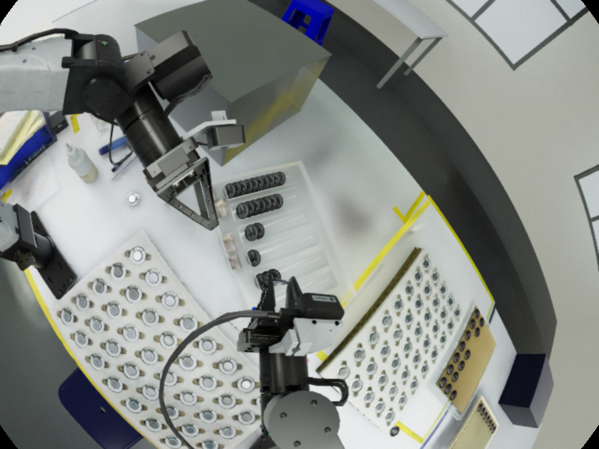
If you measured straight from the white tray seen at (409,274) to the dark box seen at (531,368) with a ruler, what would you get?
=> 33.6 inches
What's the range from the camera to the white tray seen at (409,274)?
=> 21.7 inches
Work out how far the dark box seen at (531,368) is from the camera's viewpoint.
=> 22.9 inches
How far does the cream-rimmed tray seen at (471,413) lie from the point of view of this shot?
=> 21.0 inches
For this image, is the camera closer to pixel (367,444) or not, when compared with pixel (155,439)?
=> no
Which one is closer to the lens, pixel (116,220) or pixel (395,217), in this image?
=> pixel (116,220)
